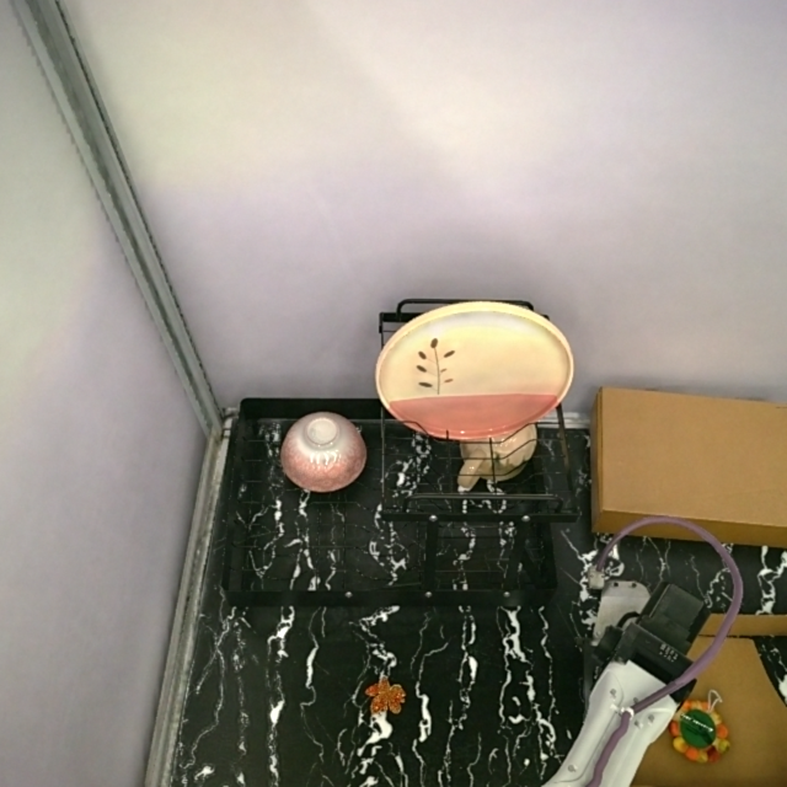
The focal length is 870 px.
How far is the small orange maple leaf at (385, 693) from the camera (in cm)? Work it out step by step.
Real size ≈ 3.6 cm
Edges: (384, 677), (386, 709)
Apparent size = sqrt((386 - 384)^2 + (709 - 677)^2) = 32 px
Depth = focal length * real size / apparent size = 870 * 3.6 / 32 = 97.9 cm
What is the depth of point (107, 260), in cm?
92.0
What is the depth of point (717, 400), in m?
1.177
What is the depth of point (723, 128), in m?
0.831
